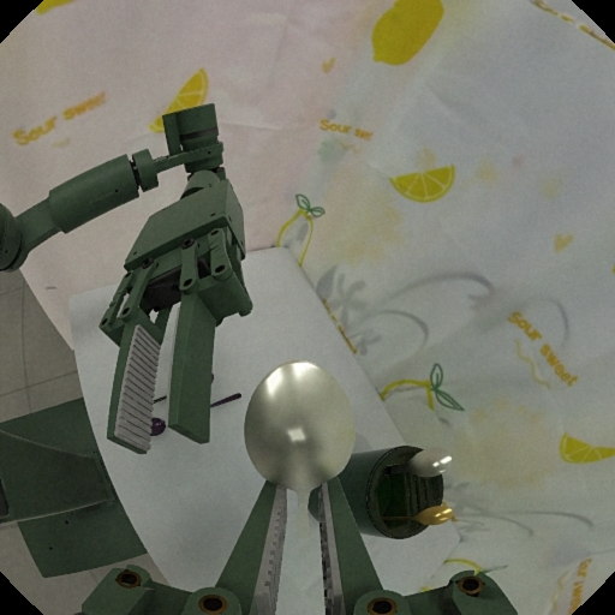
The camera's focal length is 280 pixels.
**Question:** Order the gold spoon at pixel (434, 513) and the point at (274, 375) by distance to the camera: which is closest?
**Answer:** point at (274, 375)

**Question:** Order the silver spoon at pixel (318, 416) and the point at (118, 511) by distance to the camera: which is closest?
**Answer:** silver spoon at pixel (318, 416)

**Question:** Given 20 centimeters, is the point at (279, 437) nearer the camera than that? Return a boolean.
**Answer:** True

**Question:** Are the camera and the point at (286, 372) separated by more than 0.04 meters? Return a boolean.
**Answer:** True

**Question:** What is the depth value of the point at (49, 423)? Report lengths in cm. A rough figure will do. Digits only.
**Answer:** 57

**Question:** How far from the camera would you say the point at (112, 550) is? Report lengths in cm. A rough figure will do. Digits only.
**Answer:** 45

